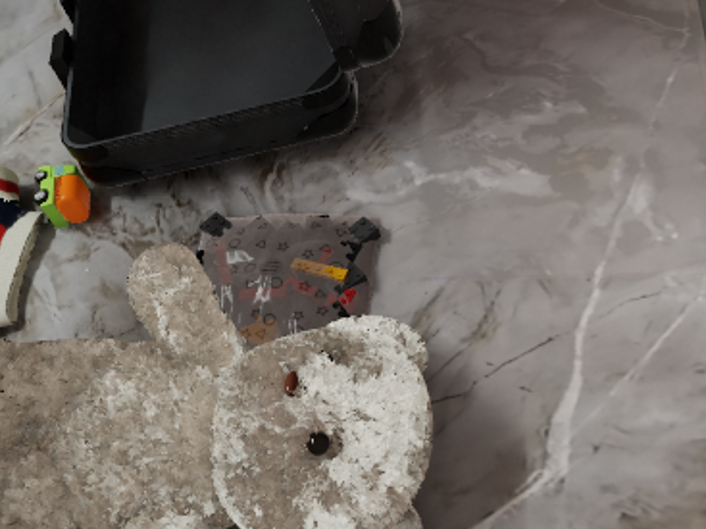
Q: Say how far the light grey teddy bear at <345, 420> is from point <170, 43>. (in metres) No need to be exact.
A: 0.46
Q: Is it the case that the light grey teddy bear at <345, 420> is closer to the camera than point <170, 43>?
A: yes
Q: Which of point <441, 341> and point <183, 210> is at the greater distance from the camera?
A: point <183, 210>
Q: Is point <445, 27> more remote from the camera than point <366, 2>?
A: yes
